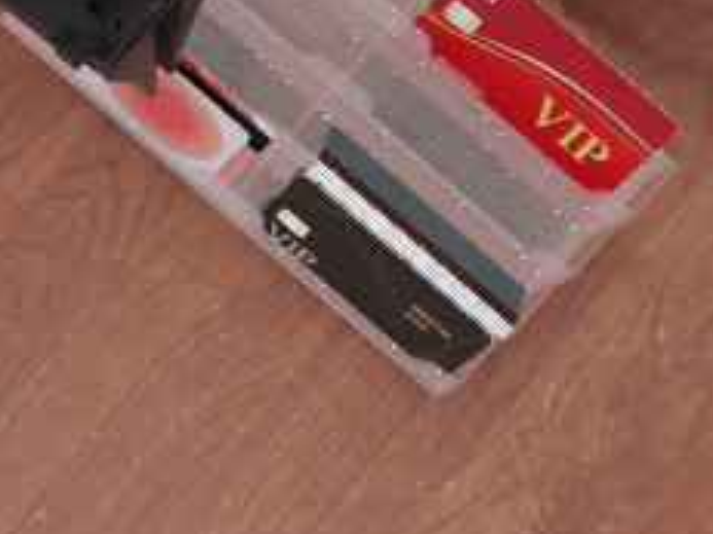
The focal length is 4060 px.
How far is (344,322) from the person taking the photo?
4.580ft

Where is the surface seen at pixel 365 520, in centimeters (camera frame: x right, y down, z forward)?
(0.3, 8.7, 139.7)

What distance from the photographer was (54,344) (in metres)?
1.386

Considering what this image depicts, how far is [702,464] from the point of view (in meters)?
1.409

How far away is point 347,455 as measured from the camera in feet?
4.581

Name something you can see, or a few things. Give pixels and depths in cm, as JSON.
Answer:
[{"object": "red credit card", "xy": [591, 106], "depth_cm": 130.7}]

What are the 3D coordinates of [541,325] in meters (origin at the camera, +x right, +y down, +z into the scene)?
(0.064, 0.020, 1.403)

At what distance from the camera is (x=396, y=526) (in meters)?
1.398

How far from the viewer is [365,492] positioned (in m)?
1.397

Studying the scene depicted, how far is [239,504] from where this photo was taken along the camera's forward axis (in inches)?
54.81

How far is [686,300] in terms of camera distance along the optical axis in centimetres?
140.9
